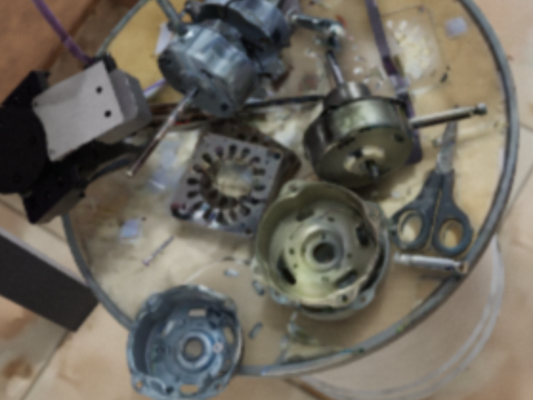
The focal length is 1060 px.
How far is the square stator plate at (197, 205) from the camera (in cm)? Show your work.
Physical size ≈ 7.6 cm
Edge pixels: (211, 231), (244, 142)
Size in pixels = √((244 - 211)² + (231 - 142)²) = 95 px
Distance from the camera = focal length · physical size / size in pixels = 1060 · 7.6 / 95 = 84.8 cm
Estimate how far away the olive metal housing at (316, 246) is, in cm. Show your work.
Physical size ≈ 9.0 cm
Edge pixels: (290, 300), (345, 189)
Size in pixels = √((345 - 290)² + (300 - 189)²) = 124 px
Distance from the camera = focal length · physical size / size in pixels = 1060 · 9.0 / 124 = 76.9 cm
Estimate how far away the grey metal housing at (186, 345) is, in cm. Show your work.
Physical size ≈ 9.2 cm
Edge pixels: (126, 345), (244, 345)
Size in pixels = 244 - 126 = 118 px
Distance from the camera = focal length · physical size / size in pixels = 1060 · 9.2 / 118 = 82.6 cm
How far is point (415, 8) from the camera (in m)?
0.903
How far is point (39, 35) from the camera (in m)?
1.267
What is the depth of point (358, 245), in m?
0.794
